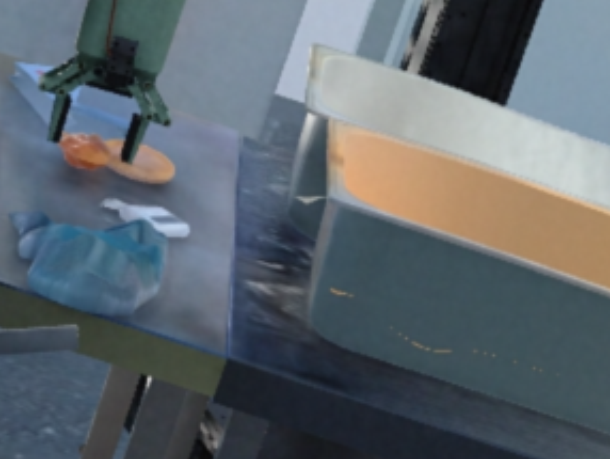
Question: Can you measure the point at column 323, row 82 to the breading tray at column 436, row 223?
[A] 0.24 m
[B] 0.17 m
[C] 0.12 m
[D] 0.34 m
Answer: [D]

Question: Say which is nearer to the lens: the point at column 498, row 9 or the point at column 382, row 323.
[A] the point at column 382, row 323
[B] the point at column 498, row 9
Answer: [A]

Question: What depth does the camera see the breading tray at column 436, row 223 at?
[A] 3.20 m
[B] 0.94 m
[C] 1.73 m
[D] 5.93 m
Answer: [A]

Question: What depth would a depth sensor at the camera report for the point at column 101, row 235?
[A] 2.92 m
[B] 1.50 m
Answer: [A]

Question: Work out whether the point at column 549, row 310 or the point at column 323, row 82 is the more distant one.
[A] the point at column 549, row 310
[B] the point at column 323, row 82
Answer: [B]

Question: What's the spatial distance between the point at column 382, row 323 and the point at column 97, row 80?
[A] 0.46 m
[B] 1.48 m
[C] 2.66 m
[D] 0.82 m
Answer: [A]

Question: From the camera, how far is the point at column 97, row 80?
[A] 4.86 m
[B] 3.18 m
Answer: [B]

